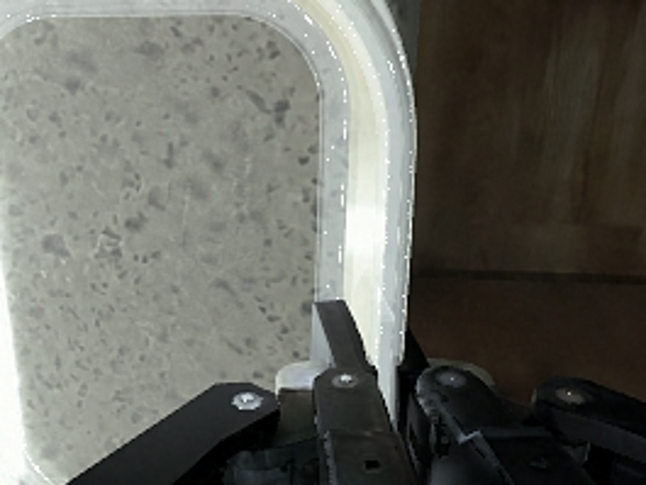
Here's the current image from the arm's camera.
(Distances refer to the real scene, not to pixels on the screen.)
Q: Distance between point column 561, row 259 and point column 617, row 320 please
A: 229 mm
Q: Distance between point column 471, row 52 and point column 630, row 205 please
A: 314 mm
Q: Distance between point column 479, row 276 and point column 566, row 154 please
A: 210 mm
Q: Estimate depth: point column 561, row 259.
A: 1095 mm
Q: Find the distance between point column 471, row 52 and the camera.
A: 1017 mm
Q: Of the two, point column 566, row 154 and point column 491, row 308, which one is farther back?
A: point column 566, row 154
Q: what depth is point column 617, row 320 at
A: 877 mm
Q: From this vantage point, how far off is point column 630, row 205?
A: 1071 mm
